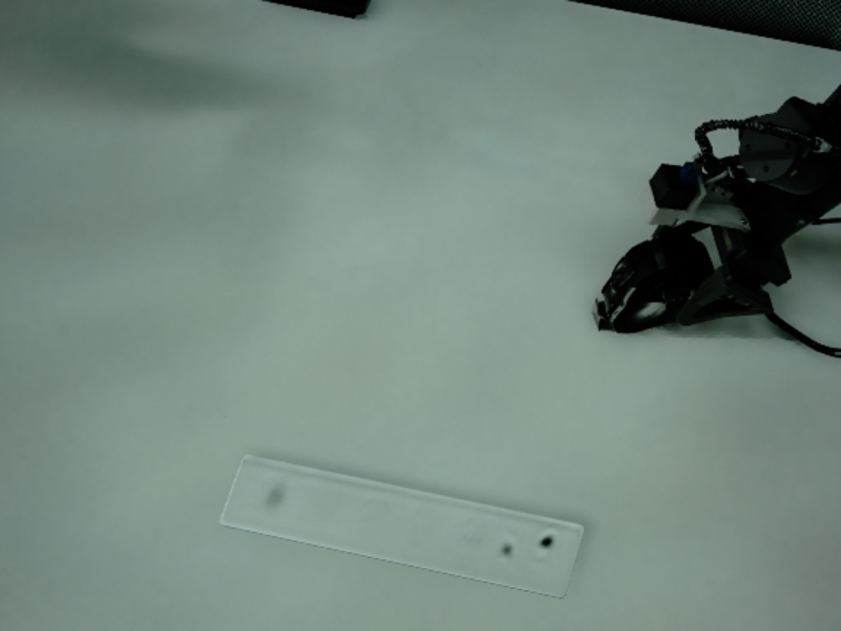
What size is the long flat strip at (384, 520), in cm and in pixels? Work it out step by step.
Real size ≈ 29.5 cm
Edge pixels: (232, 488), (575, 562)
Size in the image = sqrt((575 - 232)^2 + (562 - 488)^2) = 351 px
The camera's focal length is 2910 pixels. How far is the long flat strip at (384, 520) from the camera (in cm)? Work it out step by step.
Distance from the camera = focal length * real size / size in the image = 2910 * 29.5 / 351 = 244.6 cm
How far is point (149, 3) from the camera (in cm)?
276.4
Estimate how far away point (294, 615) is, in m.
2.365
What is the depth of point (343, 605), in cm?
237.1
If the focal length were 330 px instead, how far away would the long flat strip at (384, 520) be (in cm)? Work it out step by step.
Distance from the camera = focal length * real size / size in the image = 330 * 29.5 / 351 = 27.7 cm
